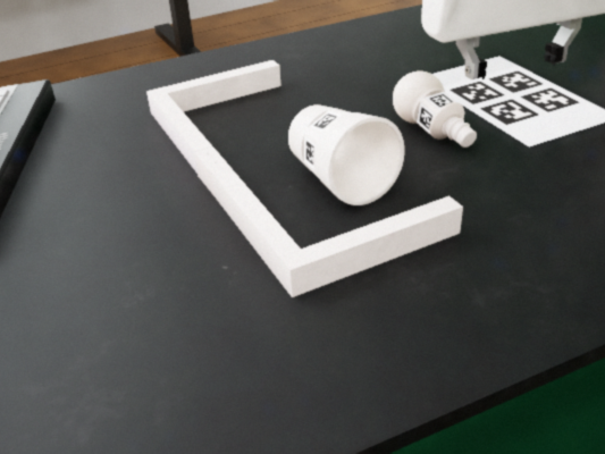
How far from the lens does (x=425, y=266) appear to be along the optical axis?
1.865 feet

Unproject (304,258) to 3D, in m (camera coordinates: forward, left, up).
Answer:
(0.536, -0.002, -0.025)

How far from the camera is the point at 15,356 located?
504 mm

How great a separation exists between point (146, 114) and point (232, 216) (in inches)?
10.45

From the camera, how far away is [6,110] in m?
0.79

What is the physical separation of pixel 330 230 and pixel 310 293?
8.6 centimetres

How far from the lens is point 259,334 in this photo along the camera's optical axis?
0.51 m

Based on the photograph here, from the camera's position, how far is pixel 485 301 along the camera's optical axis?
1.742 ft

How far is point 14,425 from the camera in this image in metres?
0.45

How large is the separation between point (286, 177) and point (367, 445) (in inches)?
12.96

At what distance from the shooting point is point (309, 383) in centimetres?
47.2

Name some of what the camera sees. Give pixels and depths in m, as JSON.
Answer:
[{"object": "white light bulb", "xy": [417, 94], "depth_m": 0.730}, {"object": "white lamp shade", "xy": [359, 173], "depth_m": 0.675}]

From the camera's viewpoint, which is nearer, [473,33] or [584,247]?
[584,247]

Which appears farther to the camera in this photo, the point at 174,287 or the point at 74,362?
the point at 174,287

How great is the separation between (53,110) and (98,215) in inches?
10.33

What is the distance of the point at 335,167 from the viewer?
691 millimetres

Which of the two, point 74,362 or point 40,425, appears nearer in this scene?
point 40,425

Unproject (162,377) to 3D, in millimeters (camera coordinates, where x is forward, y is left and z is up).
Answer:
(481, 101, -109)
